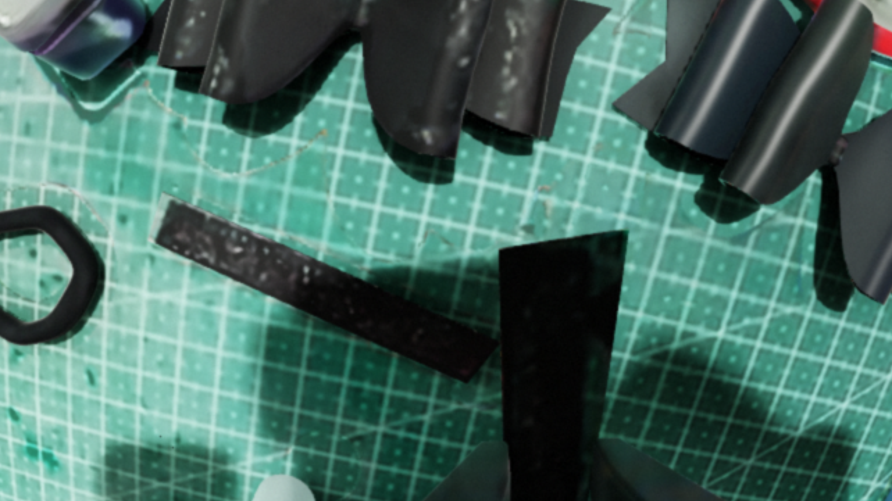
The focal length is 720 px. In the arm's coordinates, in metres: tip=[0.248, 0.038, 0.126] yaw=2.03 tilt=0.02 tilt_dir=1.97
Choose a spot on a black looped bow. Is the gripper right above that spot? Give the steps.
Black looped bow: pixel (745, 64)
Going straight down, the gripper lands at: (522, 357)
Gap right in the picture ≈ 0.044 m
Gap up in the picture ≈ 0.064 m
Picture right, in the arm's axes = (cos(yaw), sin(yaw)) = (cos(2.03), sin(2.03)) = (-0.443, 0.896)
Picture up, in the arm's axes = (-sin(yaw), cos(yaw)) = (-0.896, -0.443)
Move = gap right * picture right + gap up * picture up = 0.044 * (-0.443, 0.896) + 0.064 * (-0.896, -0.443) = (-0.077, 0.011) m
New position = tip + move = (0.248, 0.038) + (-0.077, 0.011) = (0.171, 0.049) m
Distance to move = sqrt((-0.077)^2 + 0.011^2) = 0.078 m
Lined up (within 0.02 m)? 0.078 >= 0.02, so no
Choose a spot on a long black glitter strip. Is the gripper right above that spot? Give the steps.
Long black glitter strip: pixel (249, 258)
Going straight down, the gripper lands at: (522, 357)
Gap right in the picture ≈ -0.058 m
Gap up in the picture ≈ 0.025 m
Picture right, in the arm's axes = (cos(yaw), sin(yaw)) = (cos(2.03), sin(2.03)) = (-0.443, 0.896)
Picture up, in the arm's axes = (-sin(yaw), cos(yaw)) = (-0.896, -0.443)
Move = gap right * picture right + gap up * picture up = -0.058 * (-0.443, 0.896) + 0.025 * (-0.896, -0.443) = (0.003, -0.063) m
New position = tip + move = (0.248, 0.038) + (0.003, -0.063) = (0.251, -0.025) m
Distance to move = sqrt(0.003^2 + (-0.063)^2) = 0.063 m
Lined up (within 0.02 m)? 0.063 >= 0.02, so no
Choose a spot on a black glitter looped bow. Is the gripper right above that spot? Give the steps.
Black glitter looped bow: pixel (449, 57)
Going straight down, the gripper lands at: (522, 357)
Gap right in the picture ≈ -0.013 m
Gap up in the picture ≈ 0.064 m
Picture right, in the arm's axes = (cos(yaw), sin(yaw)) = (cos(2.03), sin(2.03)) = (-0.443, 0.896)
Picture up, in the arm's axes = (-sin(yaw), cos(yaw)) = (-0.896, -0.443)
Move = gap right * picture right + gap up * picture up = -0.013 * (-0.443, 0.896) + 0.064 * (-0.896, -0.443) = (-0.052, -0.040) m
New position = tip + move = (0.248, 0.038) + (-0.052, -0.040) = (0.196, -0.002) m
Distance to move = sqrt((-0.052)^2 + (-0.040)^2) = 0.066 m
Lined up (within 0.02 m)? 0.066 >= 0.02, so no
